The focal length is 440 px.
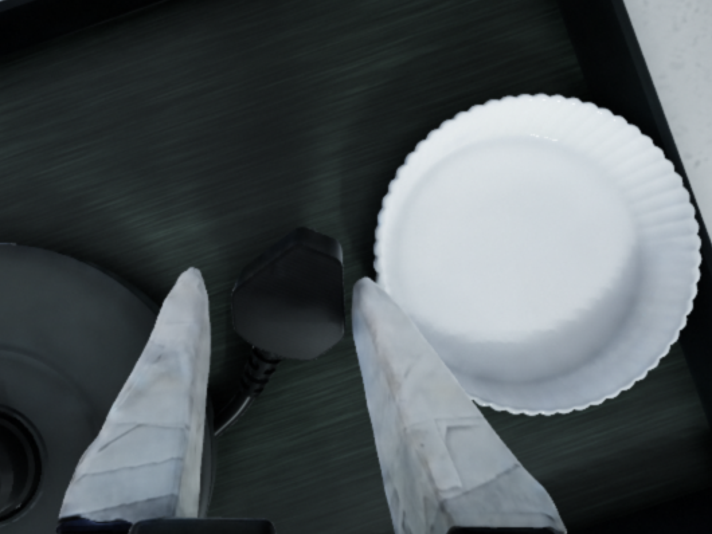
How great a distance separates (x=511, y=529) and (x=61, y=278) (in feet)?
0.43

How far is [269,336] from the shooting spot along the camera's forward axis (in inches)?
4.92

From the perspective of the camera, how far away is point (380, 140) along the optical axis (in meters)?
0.17

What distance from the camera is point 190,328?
97 millimetres

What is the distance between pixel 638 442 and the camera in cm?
17.9

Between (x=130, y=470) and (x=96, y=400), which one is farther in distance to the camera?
(x=96, y=400)

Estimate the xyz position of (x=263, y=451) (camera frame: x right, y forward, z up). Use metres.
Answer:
(-0.036, 0.145, -0.067)

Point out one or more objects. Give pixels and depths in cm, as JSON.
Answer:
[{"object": "white saucer", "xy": [524, 205], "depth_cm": 17.4}]

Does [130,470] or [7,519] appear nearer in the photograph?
[130,470]

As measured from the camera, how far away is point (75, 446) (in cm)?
11.3

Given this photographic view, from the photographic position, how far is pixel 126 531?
0.179 ft

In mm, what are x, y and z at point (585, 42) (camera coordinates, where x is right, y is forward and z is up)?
(70, 186, 75)

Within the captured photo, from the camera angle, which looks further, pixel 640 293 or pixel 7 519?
pixel 640 293

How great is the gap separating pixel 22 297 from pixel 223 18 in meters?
0.12

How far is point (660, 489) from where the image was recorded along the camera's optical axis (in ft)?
0.58

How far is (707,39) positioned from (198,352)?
0.710 feet

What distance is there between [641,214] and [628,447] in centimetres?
8.1

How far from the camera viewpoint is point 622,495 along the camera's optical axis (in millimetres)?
175
